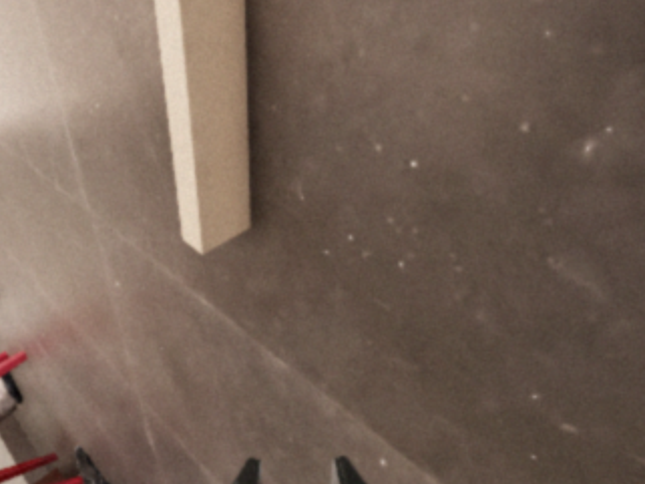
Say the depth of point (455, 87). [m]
0.186 meters

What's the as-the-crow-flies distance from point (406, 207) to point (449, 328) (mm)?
59 millimeters

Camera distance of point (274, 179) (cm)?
28.3 centimeters

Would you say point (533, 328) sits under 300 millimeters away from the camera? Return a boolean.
true

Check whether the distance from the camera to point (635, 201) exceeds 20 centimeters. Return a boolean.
false

